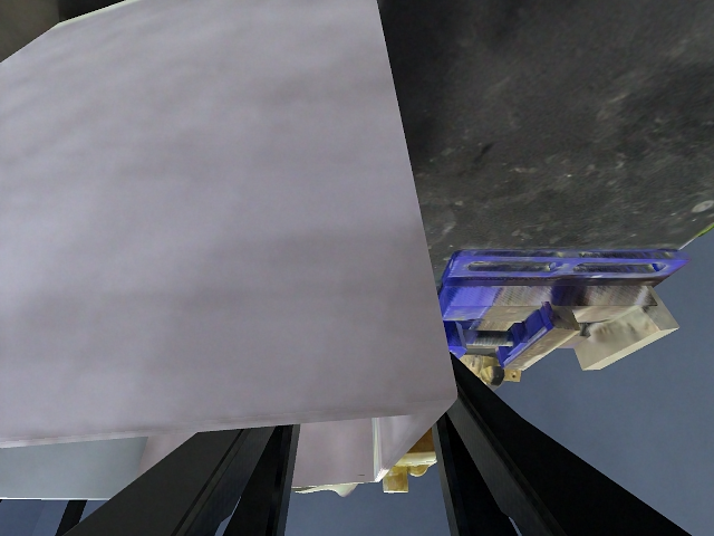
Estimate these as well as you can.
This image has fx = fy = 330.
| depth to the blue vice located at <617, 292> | 26.9 cm |
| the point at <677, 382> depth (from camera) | 106.3 cm |
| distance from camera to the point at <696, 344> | 100.3 cm |
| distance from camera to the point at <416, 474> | 42.9 cm |
